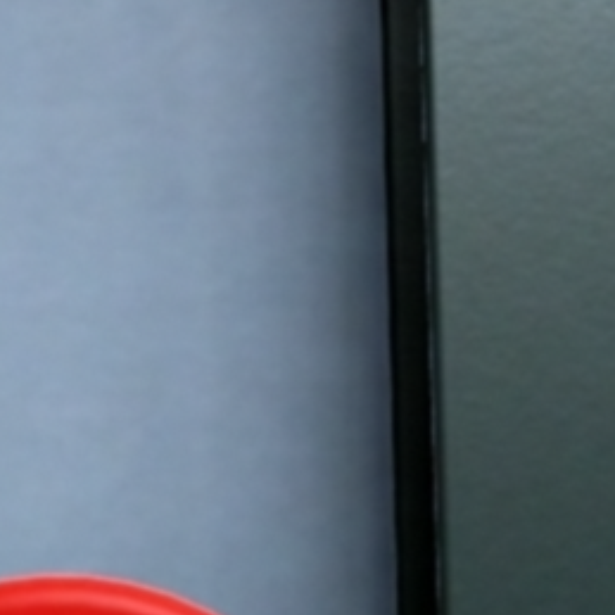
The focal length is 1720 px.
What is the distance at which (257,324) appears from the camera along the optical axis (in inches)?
6.57

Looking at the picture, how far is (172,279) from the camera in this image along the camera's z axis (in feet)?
0.55

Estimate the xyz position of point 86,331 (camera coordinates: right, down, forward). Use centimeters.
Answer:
(-2.1, 0.2, 16.6)

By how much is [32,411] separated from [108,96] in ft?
0.11

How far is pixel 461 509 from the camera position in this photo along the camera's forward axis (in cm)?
12.9

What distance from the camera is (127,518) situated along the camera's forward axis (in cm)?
16.2

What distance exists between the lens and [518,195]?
0.440 feet

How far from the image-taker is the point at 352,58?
0.17 m

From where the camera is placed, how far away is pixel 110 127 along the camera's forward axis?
0.17 m

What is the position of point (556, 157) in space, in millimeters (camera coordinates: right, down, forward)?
(19, -12, 135)

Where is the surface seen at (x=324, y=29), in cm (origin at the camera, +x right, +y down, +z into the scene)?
(0.2, -2.8, 17.4)

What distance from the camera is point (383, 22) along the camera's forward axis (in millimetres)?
170

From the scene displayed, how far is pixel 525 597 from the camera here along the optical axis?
0.13 meters
